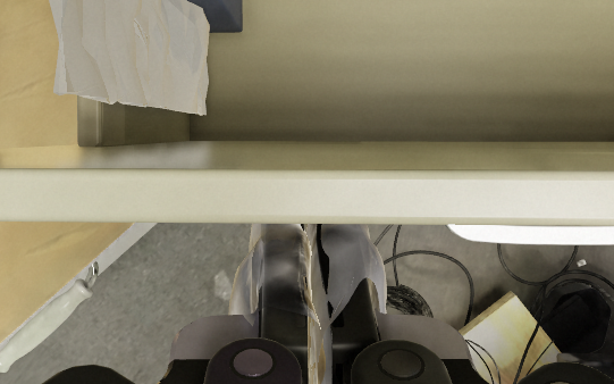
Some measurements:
Q1. How far from the camera would you say point (472, 377) is?
A1. 10.1 cm

Q2. how far away is point (11, 192) from the camera in this shot
A2. 9.2 cm

Q3. Relative to the camera, is point (532, 140) farther off than point (31, 132)? (Y/N)
A3. N

Q4. closer one? point (574, 256) / point (87, 205)
A4. point (87, 205)

